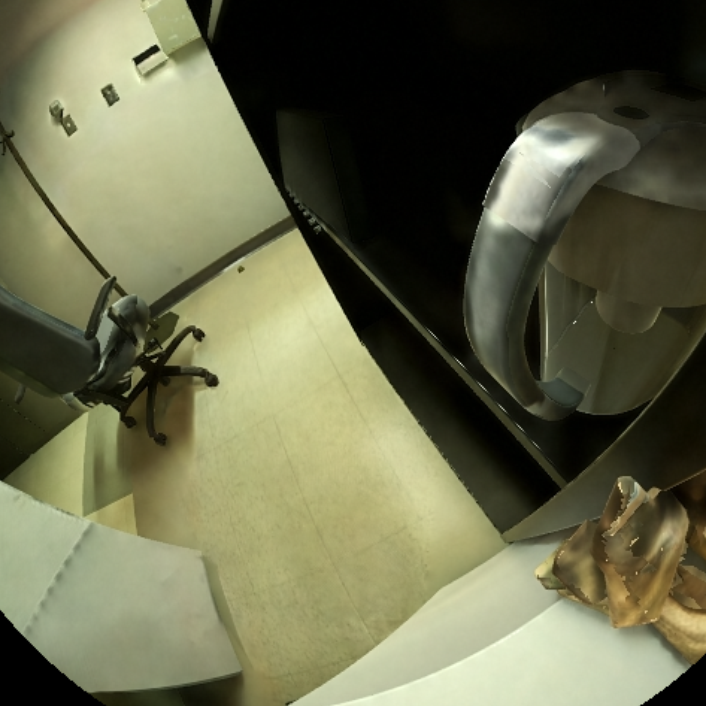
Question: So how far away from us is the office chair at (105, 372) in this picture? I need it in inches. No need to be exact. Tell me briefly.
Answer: From where the picture was taken, the office chair at (105, 372) is about 36 inches away.

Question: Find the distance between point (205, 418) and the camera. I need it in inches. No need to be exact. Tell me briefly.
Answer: The distance between the lens and point (205, 418) is 54 inches.

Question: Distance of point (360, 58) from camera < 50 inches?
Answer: Yes

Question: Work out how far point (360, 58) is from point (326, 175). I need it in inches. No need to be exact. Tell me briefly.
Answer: Point (326, 175) lies at a distance from point (360, 58) of about 17 inches.

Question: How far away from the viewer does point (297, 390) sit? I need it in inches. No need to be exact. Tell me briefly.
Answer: The camera sees point (297, 390) at a depth of 51 inches.

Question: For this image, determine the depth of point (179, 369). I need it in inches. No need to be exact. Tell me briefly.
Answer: In camera coordinates, point (179, 369) has a depth of 55 inches.

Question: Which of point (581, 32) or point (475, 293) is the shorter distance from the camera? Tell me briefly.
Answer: Of point (581, 32) and point (475, 293), nearest the camera position is point (475, 293).

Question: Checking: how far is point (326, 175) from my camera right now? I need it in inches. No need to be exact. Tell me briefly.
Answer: The camera is separated from point (326, 175) by 18 inches.

